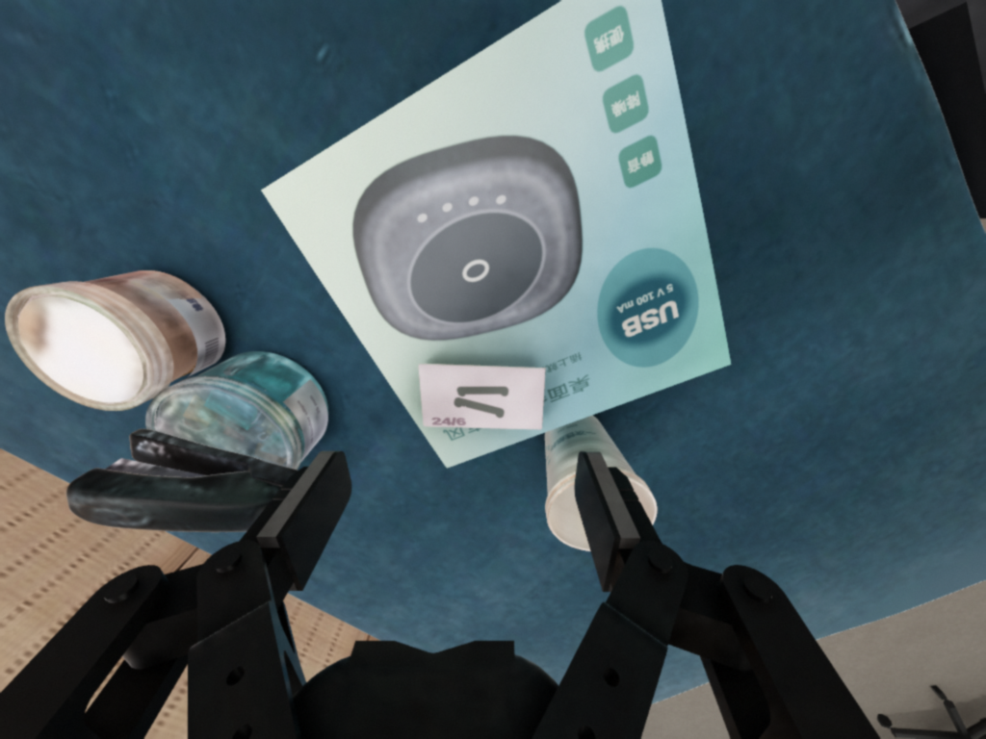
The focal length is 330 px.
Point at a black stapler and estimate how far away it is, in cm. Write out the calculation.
Location: (163, 484)
Opposite edges: (177, 530), (186, 439)
Size in the image = √((186 − 177)² + (530 − 439)²) = 91 px
Actual size ≈ 5.9 cm
Distance = focal length × actual size ÷ size in the image = 330 × 5.9 ÷ 91 = 21.4 cm
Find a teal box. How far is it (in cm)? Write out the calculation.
Location: (559, 201)
Opposite edges: (447, 73), (649, 394)
Size in the image = √((649 − 447)² + (394 − 73)²) = 379 px
Actual size ≈ 16.3 cm
Distance = focal length × actual size ÷ size in the image = 330 × 16.3 ÷ 379 = 14.2 cm
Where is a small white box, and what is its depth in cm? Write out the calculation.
Location: (468, 394)
Opposite edges: (420, 395), (543, 398)
Size in the image = √((543 − 420)² + (398 − 395)²) = 123 px
Actual size ≈ 5.8 cm
Distance = focal length × actual size ÷ size in the image = 330 × 5.8 ÷ 123 = 15.6 cm
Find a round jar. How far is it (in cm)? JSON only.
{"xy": [181, 324], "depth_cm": 22.8}
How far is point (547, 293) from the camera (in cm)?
15.0
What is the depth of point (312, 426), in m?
0.26
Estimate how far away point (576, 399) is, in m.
0.17
